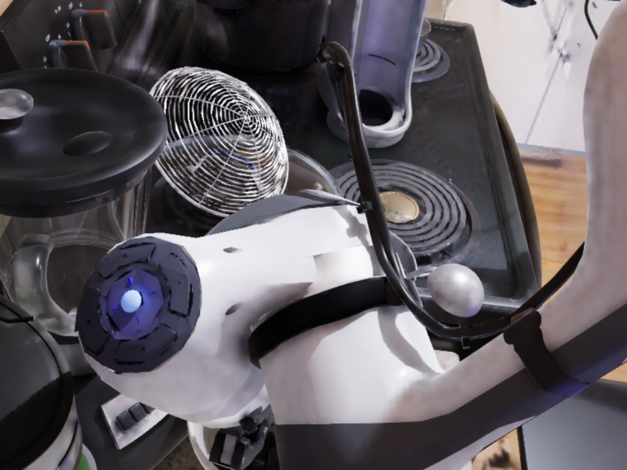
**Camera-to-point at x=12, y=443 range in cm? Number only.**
39.3

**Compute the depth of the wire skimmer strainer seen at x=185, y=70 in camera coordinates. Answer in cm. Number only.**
67.0

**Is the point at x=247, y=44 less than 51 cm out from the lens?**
No

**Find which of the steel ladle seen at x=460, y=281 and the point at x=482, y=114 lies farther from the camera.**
point at x=482, y=114

